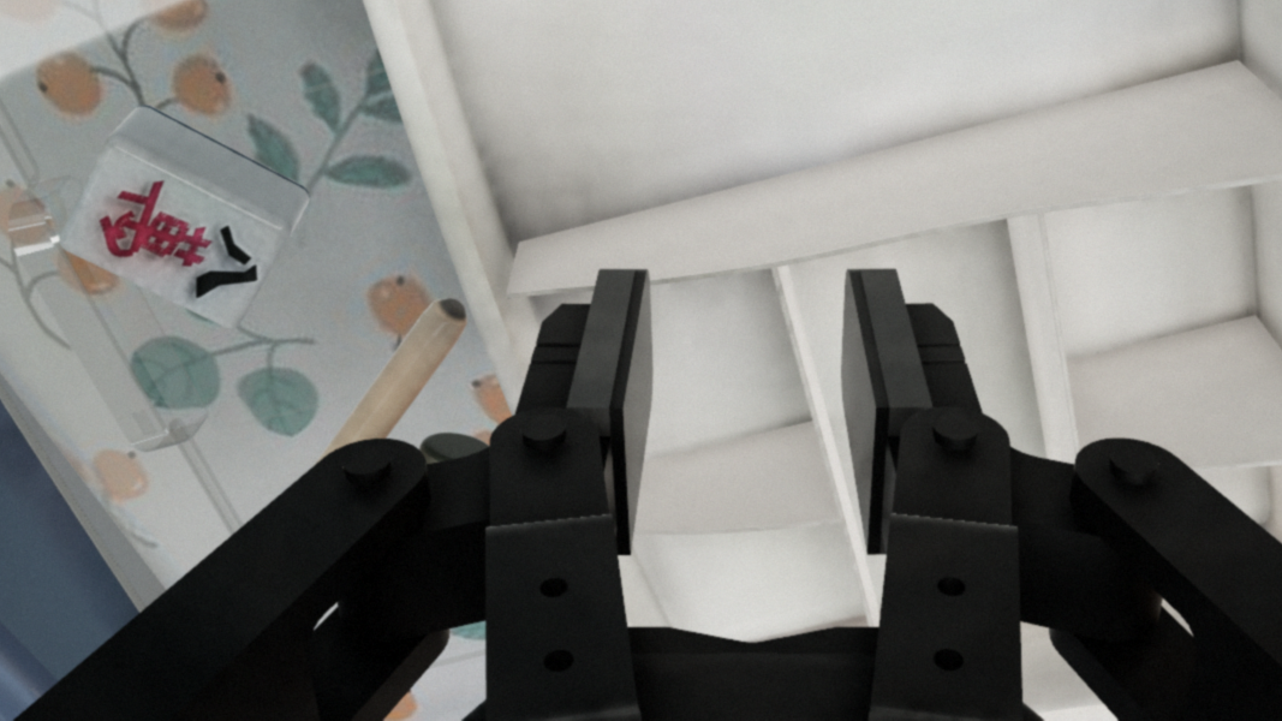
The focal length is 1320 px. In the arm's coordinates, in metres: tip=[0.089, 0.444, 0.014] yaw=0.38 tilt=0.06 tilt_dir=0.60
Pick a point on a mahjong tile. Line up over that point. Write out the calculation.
Mahjong tile: at (137, 202)
Spot straight below the gripper: (721, 133)
Gap right in the picture ≈ -0.130 m
Gap up in the picture ≈ -0.028 m
Picture right, in the arm's axes = (cos(yaw), sin(yaw)) = (cos(0.38), sin(0.38)) = (0.929, 0.371)
Picture up, in the arm's axes = (-sin(yaw), cos(yaw)) = (-0.371, 0.929)
Move = gap right · picture right + gap up · picture up = -0.130 · (0.929, 0.371) + (-0.028) · (-0.371, 0.929) = (-0.110, -0.074) m
Goal = tip + move = (0.089, 0.444) + (-0.110, -0.074) = (-0.021, 0.370) m
Distance to move = √((-0.110)² + (-0.074)²) = 0.133 m
Already lined up (within 0.02 m)? 0.133 ≥ 0.02, so no
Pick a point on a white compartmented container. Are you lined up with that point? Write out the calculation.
White compartmented container: at (1233, 403)
Spot straight below the gripper: (721, 133)
Gap right in the picture ≈ 0.099 m
Gap up in the picture ≈ -0.048 m
Picture right, in the arm's axes = (cos(yaw), sin(yaw)) = (cos(0.38), sin(0.38)) = (0.929, 0.371)
Picture up, in the arm's axes = (-sin(yaw), cos(yaw)) = (-0.371, 0.929)
Move = gap right · picture right + gap up · picture up = 0.099 · (0.929, 0.371) + (-0.048) · (-0.371, 0.929) = (0.110, -0.008) m
Goal = tip + move = (0.089, 0.444) + (0.110, -0.008) = (0.199, 0.436) m
Distance to move = √(0.110² + (-0.008)²) = 0.110 m
Lined up (within 0.02 m)? 0.110 ≥ 0.02, so no
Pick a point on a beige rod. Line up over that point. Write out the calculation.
Beige rod: at (404, 374)
Spot straight below the gripper: (721, 133)
Gap right in the picture ≈ -0.079 m
Gap up in the picture ≈ -0.082 m
Picture right, in the arm's axes = (cos(yaw), sin(yaw)) = (cos(0.38), sin(0.38)) = (0.929, 0.371)
Picture up, in the arm's axes = (-sin(yaw), cos(yaw)) = (-0.371, 0.929)
Move = gap right · picture right + gap up · picture up = -0.079 · (0.929, 0.371) + (-0.082) · (-0.371, 0.929) = (-0.043, -0.105) m
Goal = tip + move = (0.089, 0.444) + (-0.043, -0.105) = (0.046, 0.339) m
Distance to move = √((-0.043)² + (-0.105)²) = 0.113 m
Already lined up (within 0.02 m)? 0.113 ≥ 0.02, so no
